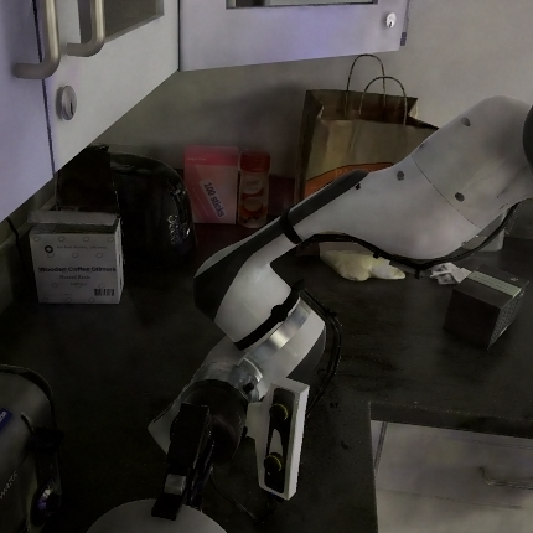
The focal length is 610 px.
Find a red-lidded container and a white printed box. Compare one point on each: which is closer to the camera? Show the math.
Red-lidded container: pixel (253, 166), depth ≈ 133.5 cm
White printed box: pixel (93, 262), depth ≈ 106.5 cm
Compare the depths: 106.5 < 133.5
Closer to the camera: white printed box
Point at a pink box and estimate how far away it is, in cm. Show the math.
Location: (212, 176)
Opposite edges: (210, 146), (210, 222)
Size in the image = 222 − 146 = 76 px
True size ≈ 17.6 cm
Depth = focal length × true size / size in the image = 610 × 17.6 / 76 = 141.3 cm
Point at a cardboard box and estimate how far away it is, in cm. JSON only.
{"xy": [501, 303], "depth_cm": 101.3}
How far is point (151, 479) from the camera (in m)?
0.767
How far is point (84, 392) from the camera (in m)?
0.900
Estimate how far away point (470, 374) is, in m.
0.980
